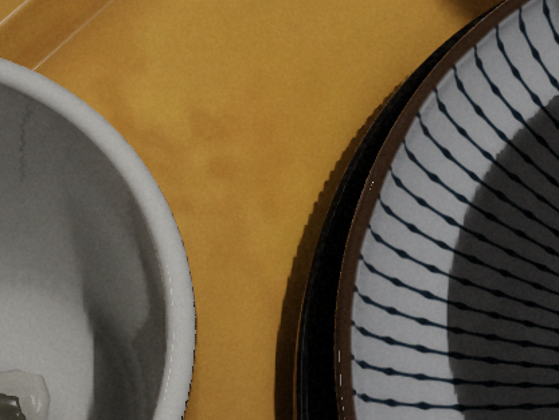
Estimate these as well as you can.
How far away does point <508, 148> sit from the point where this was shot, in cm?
I'd estimate 24.5 centimetres.
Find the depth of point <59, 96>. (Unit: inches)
Roughly 6.6 inches from the viewpoint.
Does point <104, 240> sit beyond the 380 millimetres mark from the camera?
no
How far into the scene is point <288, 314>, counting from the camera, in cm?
Estimated at 26.0 centimetres.
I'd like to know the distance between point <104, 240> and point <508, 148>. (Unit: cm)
8.5 centimetres or so.
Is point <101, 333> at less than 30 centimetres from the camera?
yes
